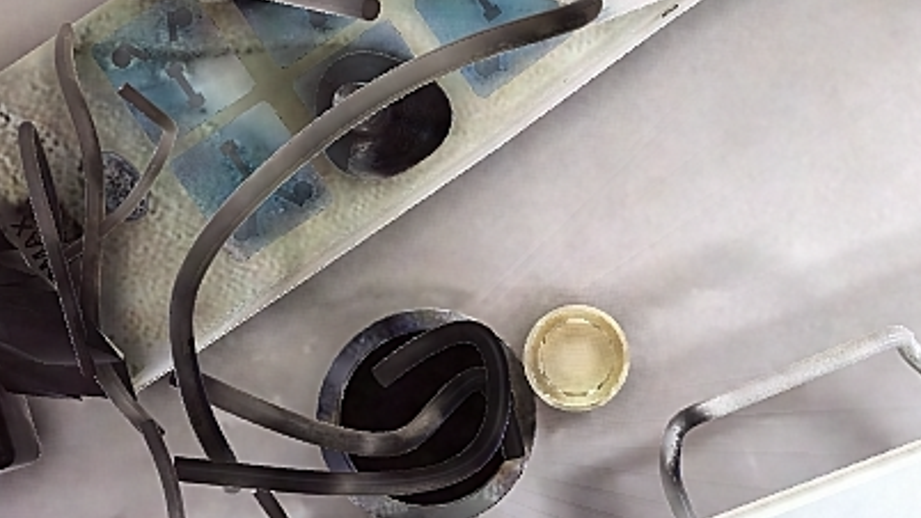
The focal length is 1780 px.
(1) Find the true width of the cream bottle cap. Answer in cm.
Solution: About 3 centimetres
(2) How far is the cream bottle cap from where the picture was taken? Answer in cm.
Solution: About 53 centimetres
